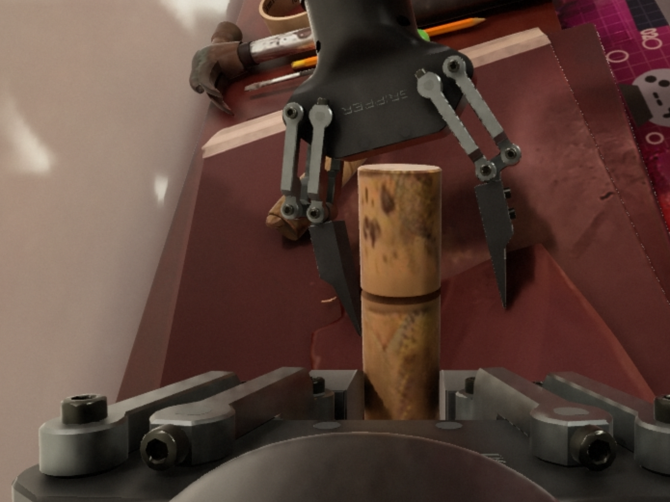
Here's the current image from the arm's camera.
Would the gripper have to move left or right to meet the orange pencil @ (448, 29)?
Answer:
right
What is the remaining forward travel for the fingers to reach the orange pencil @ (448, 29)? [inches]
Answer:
10.9
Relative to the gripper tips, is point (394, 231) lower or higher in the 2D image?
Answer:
higher
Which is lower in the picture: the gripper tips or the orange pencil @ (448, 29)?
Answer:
the gripper tips
